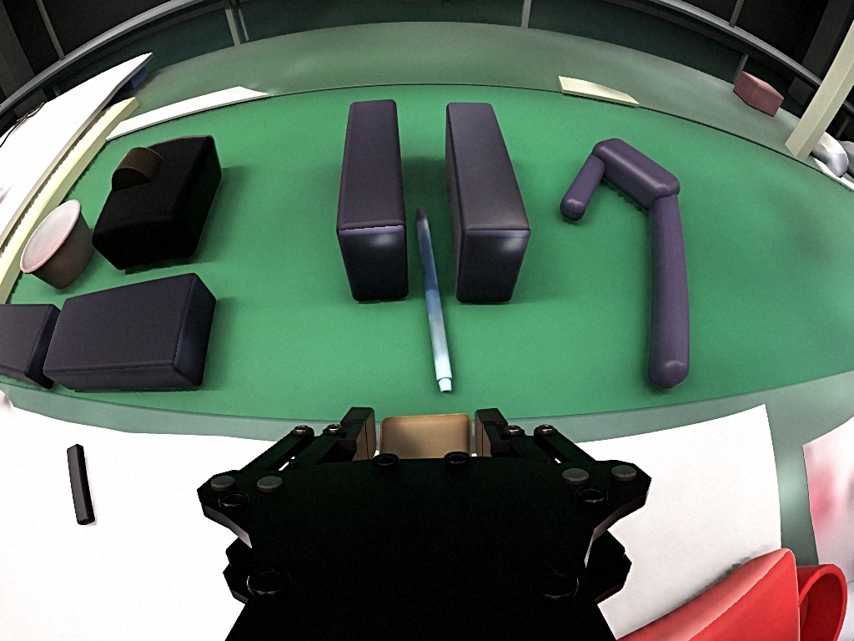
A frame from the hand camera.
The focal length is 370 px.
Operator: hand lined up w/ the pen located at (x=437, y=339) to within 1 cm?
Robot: no
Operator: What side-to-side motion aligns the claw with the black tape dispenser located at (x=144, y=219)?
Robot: left: 19.4 cm
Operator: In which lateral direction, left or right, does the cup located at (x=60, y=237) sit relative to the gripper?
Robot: left
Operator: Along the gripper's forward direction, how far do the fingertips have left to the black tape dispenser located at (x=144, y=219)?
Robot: 7.2 cm
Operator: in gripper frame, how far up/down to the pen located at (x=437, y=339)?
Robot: up: 2.6 cm
